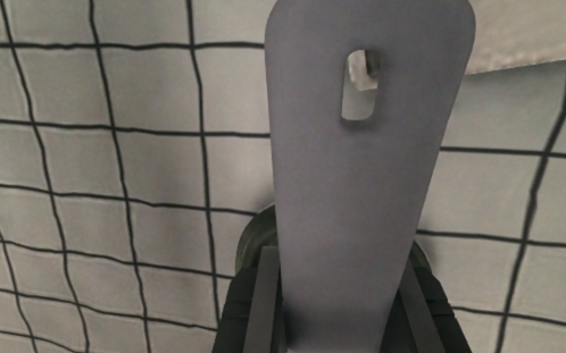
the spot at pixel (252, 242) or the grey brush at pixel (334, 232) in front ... grey brush at pixel (334, 232)
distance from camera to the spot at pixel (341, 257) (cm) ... 6.4
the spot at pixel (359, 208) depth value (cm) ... 5.6
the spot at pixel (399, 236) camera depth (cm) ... 6.0
